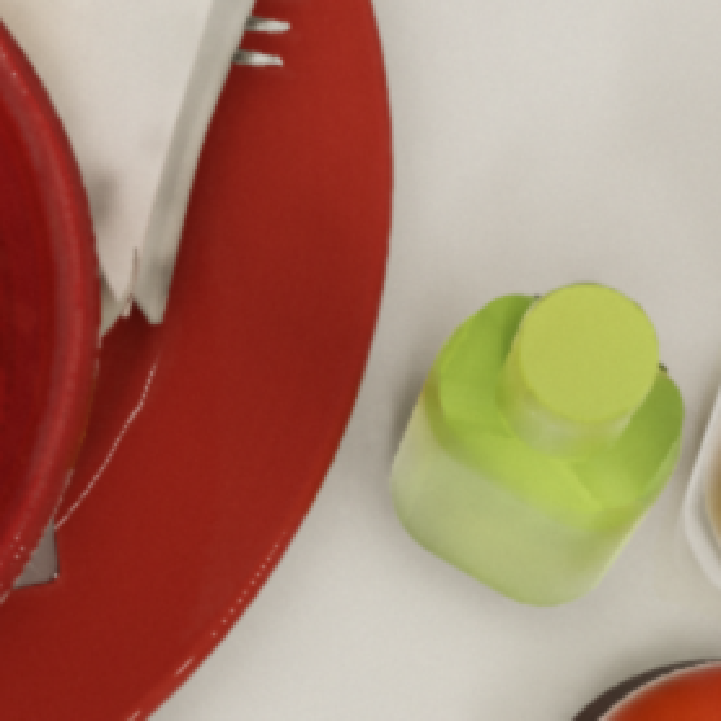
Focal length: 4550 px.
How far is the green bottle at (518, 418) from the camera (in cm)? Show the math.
Physical size ≈ 4.1 cm
Edges: (430, 367), (658, 499)
Size in the image = √((658 - 430)² + (499 - 367)²) = 263 px
Depth = focal length · physical size / size in the image = 4550 · 4.1 / 263 = 70.9 cm
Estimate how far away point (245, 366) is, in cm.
77.2
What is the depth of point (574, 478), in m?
0.699
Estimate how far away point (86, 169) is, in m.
0.773
